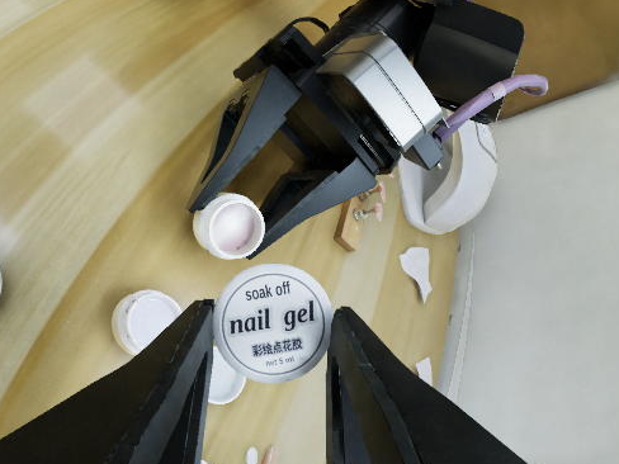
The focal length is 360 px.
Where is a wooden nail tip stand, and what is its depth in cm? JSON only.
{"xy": [346, 238], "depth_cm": 28.5}
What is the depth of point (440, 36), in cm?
17.9
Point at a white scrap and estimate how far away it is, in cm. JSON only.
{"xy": [416, 259], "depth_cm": 36.1}
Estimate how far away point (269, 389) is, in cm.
21.7
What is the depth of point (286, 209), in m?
0.191
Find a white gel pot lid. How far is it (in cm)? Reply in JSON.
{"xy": [258, 307], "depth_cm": 9.5}
